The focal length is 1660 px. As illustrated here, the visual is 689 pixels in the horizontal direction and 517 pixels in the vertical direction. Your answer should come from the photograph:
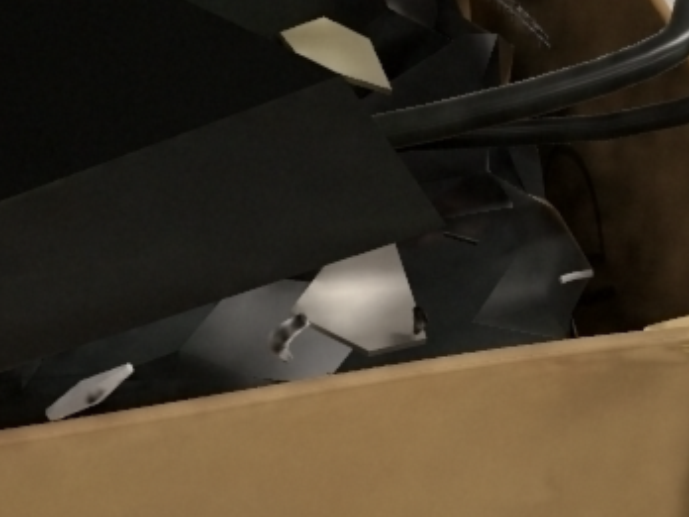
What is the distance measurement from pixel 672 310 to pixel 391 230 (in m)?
0.122

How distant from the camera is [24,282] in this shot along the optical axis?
0.244m

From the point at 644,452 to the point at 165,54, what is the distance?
0.120 meters

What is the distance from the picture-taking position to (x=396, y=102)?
0.373 metres

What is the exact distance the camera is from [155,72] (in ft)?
0.717

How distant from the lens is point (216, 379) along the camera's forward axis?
30.8cm

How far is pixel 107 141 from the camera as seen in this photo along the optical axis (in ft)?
0.703

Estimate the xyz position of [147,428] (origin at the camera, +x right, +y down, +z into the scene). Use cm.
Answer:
(-3.0, 2.6, 25.8)

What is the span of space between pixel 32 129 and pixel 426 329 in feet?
0.390

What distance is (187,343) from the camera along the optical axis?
0.305 metres

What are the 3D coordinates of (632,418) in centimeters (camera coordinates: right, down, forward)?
(4.9, 2.7, 28.4)

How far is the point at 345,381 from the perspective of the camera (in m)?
0.264

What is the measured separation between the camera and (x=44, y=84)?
22.2 cm

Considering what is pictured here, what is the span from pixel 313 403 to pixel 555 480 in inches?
1.96

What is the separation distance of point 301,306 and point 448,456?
1.38 inches

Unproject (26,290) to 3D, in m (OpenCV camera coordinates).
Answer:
(-0.047, 0.005, 0.247)

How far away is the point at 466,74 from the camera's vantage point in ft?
1.214
